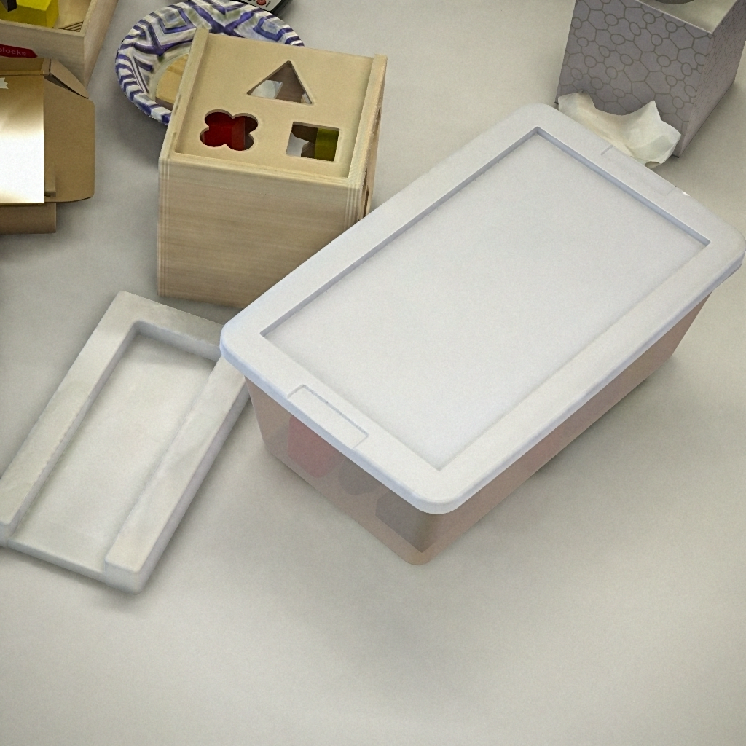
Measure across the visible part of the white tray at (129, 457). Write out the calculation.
Real size: about 12.0 cm
Edges: (49, 400), (200, 484)
Size in the image = sqrt((200 - 49)^2 + (484 - 400)^2) = 173 px
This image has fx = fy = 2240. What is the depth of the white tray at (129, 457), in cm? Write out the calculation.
Distance from the camera = focal length * real size / size in the image = 2240 * 12.0 / 173 = 155.4 cm
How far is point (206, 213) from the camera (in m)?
1.567
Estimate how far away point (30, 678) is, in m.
1.426
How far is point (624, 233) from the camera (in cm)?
155.5
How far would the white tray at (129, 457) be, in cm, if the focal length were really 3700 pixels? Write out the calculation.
Distance from the camera = focal length * real size / size in the image = 3700 * 12.0 / 173 = 256.6 cm
